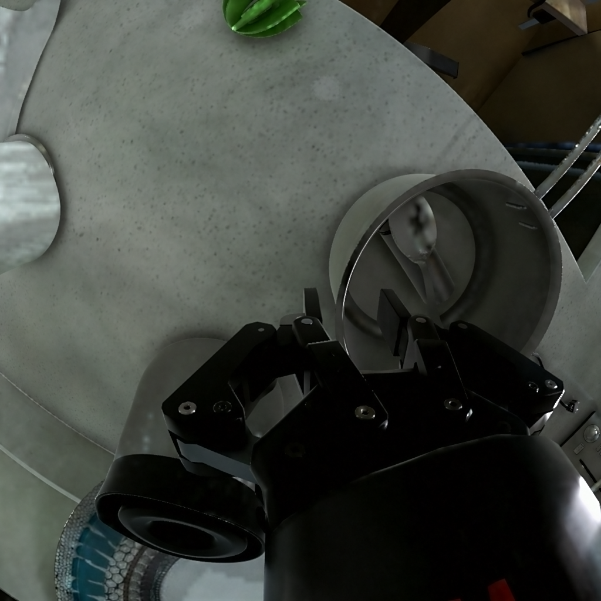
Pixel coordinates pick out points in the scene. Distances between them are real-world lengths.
[request] What is the Euclidean distance between the point at (147, 520) and the point at (525, 198)? A rough figure will do. Reply in plain English.
[reply] About 32 centimetres.
[request] Which is the far one, the point at (502, 395) or the metal spoon @ (407, 223)? Reply in plain English.
[reply] The metal spoon @ (407, 223) is deeper.
[request] The point at (212, 350) or the point at (344, 403), which one's closer? Reply in plain English.
[reply] Pretty sure it's the point at (344, 403).
[request] I'd like the distance from the camera to the point at (147, 520). A rough figure will do. Reply in plain English.
[reply] It's roughly 15 centimetres from the lens.
[request] How far does the camera sit from the point at (348, 456)? A rough figure will do. Reply in plain English.
[reply] 7 centimetres.
[request] I'd like to know the distance between the point at (348, 456) and the metal spoon @ (407, 223). A rough figure will do. Reply in plain English.
[reply] Roughly 16 centimetres.
[request] Which is nearest the camera out of the point at (525, 198) and the point at (496, 24)? Reply in plain English.
[reply] It's the point at (525, 198).
